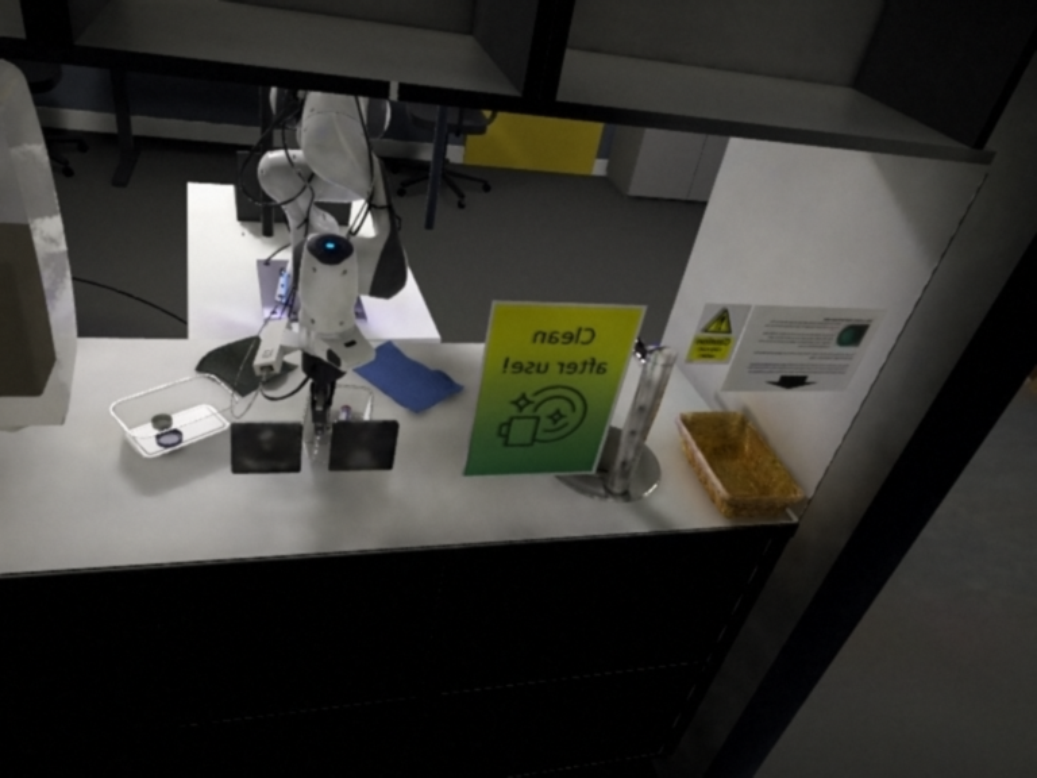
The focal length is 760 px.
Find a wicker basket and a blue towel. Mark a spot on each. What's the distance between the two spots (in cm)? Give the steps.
Wicker basket: pixel (713, 443), depth ~ 149.3 cm
Blue towel: pixel (400, 386), depth ~ 148.1 cm
Gap in the image plane ~ 62.3 cm
Depth gap = 149.3 - 148.1 = 1.2 cm
Total distance = sqrt(gap in the image plane**2 + depth gap**2) = sqrt(62.3**2 + 1.2**2) = 62.3 cm
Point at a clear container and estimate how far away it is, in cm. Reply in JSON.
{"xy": [196, 416], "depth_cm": 131.1}
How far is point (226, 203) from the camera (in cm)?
233.3
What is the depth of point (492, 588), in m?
1.264
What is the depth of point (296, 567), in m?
1.116
